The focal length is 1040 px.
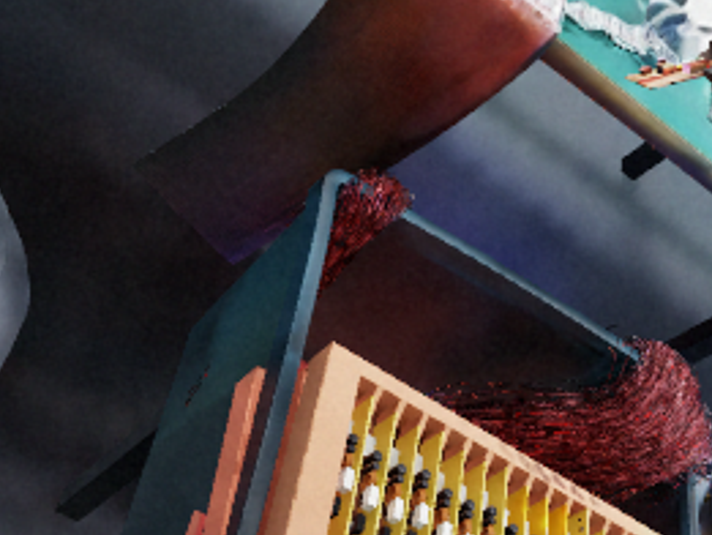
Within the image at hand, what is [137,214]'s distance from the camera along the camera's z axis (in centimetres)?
144.9

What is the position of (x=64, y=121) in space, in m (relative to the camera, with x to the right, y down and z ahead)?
(-0.384, -0.194, 1.452)

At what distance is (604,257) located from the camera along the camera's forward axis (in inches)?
80.36

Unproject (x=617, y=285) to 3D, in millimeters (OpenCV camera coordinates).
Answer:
(520, 35, 2025)

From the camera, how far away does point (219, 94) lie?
1.641m

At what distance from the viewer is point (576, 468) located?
897 mm

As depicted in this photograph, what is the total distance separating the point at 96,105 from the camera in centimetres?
149.7

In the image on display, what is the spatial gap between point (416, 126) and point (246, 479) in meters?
0.334

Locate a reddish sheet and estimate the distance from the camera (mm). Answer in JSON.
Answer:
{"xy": [405, 20], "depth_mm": 765}

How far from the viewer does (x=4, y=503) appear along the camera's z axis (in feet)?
3.841

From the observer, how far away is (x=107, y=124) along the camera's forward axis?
58.73 inches

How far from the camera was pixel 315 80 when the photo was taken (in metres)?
0.846

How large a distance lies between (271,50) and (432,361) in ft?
3.087
